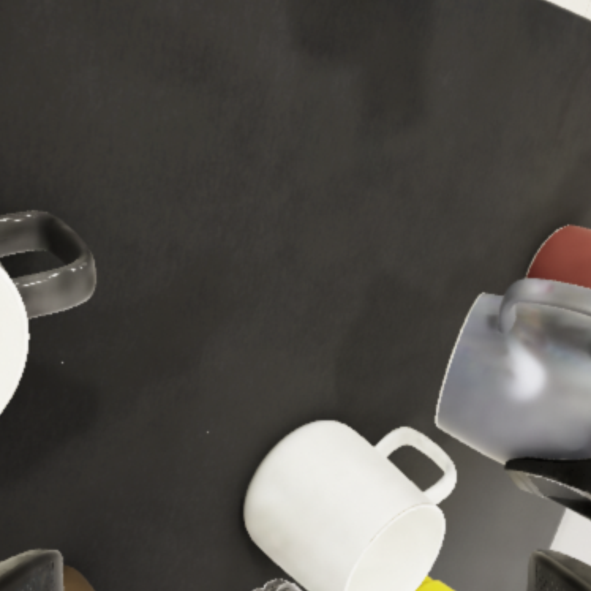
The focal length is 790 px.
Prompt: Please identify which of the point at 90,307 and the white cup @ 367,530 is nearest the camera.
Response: The point at 90,307.

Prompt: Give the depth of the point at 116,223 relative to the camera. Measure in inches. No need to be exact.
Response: 14in.

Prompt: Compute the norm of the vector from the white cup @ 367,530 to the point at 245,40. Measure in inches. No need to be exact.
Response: 10in.

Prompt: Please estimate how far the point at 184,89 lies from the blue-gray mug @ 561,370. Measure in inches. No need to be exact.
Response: 9in.

